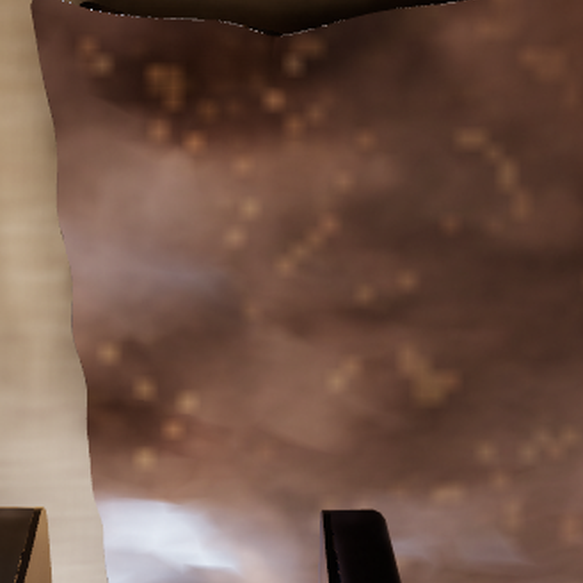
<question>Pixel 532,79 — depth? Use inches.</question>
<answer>It's 3.9 inches away.</answer>
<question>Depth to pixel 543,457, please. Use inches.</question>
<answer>Around 5.2 inches.</answer>
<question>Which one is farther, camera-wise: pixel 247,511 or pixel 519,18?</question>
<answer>Pixel 247,511 is further.</answer>
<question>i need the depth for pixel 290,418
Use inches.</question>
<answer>Its depth is about 4.9 inches.</answer>
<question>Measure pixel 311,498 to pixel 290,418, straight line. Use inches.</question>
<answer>Close to 0.6 inches.</answer>
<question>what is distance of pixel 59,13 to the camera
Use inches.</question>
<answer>3.6 inches, roughly.</answer>
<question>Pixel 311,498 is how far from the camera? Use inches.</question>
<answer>Estimated at 5.3 inches.</answer>
